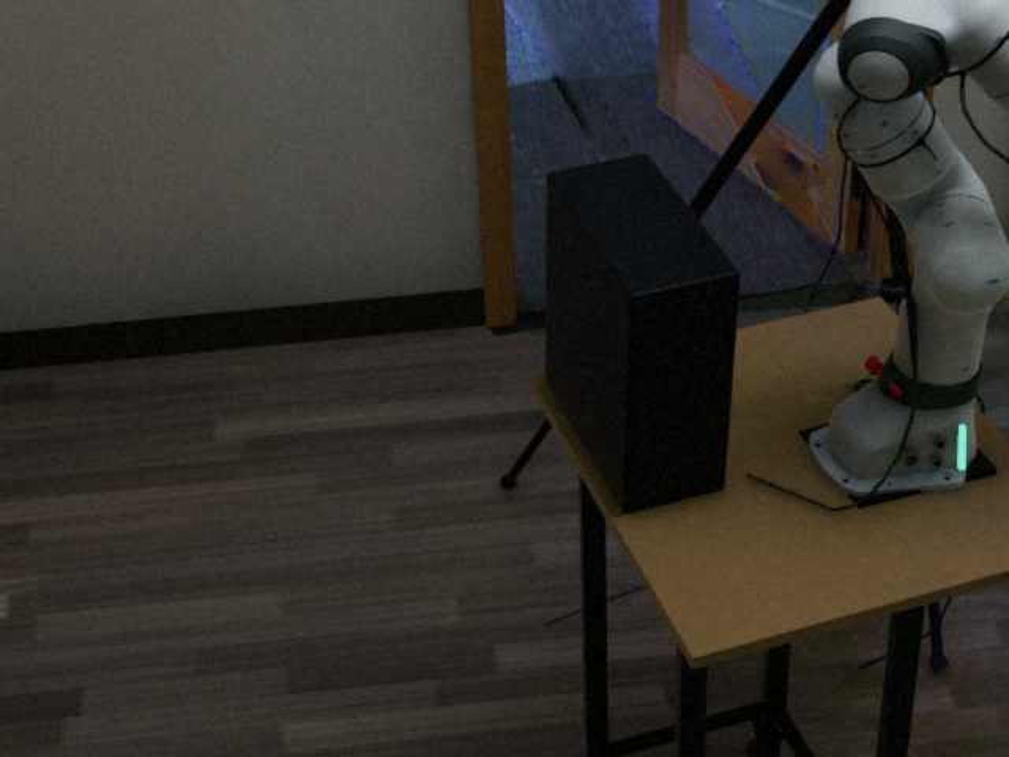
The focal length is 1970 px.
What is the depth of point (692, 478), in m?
2.528
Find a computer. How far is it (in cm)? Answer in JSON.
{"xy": [637, 379], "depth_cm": 239.9}
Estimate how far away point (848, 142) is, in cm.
232.3
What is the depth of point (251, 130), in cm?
395.2
